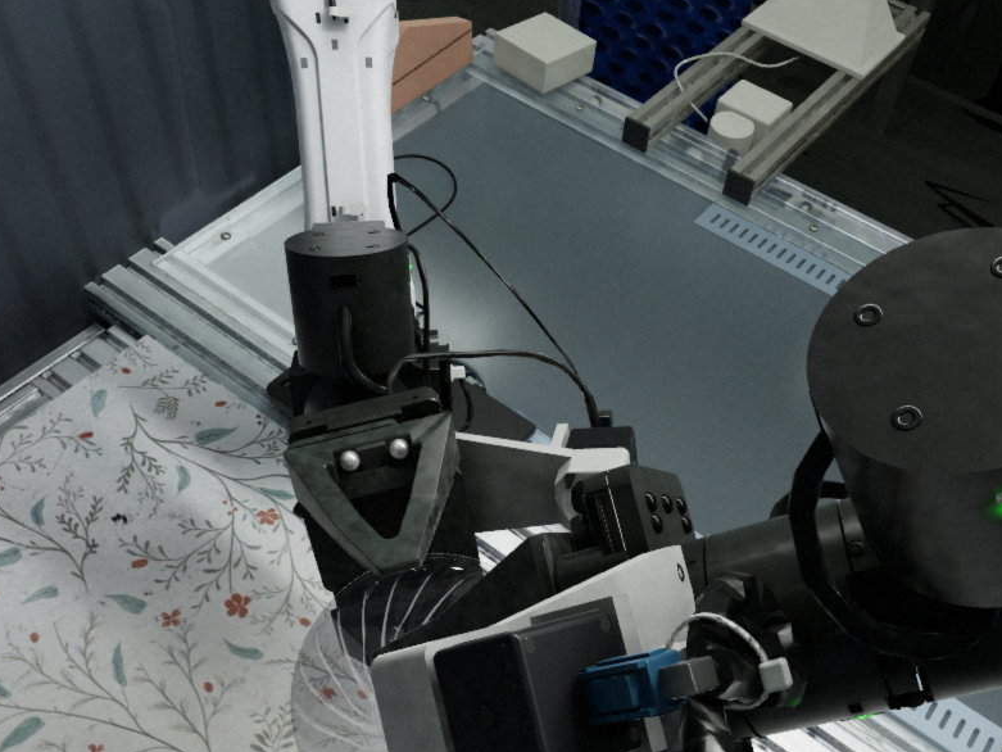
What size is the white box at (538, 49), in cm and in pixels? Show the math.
Actual size ≈ 10.1 cm
Edge pixels: (503, 29), (583, 75)
Size in pixels = √((583 − 503)² + (75 − 29)²) = 92 px
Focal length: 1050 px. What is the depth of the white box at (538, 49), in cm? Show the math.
Distance = focal length × actual size ÷ size in pixels = 1050 × 10.1 ÷ 92 = 115.3 cm
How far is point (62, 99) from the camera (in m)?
0.811
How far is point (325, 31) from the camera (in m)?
0.535
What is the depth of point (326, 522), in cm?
39.5
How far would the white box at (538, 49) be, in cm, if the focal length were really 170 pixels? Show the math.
Distance = focal length × actual size ÷ size in pixels = 170 × 10.1 ÷ 92 = 18.7 cm
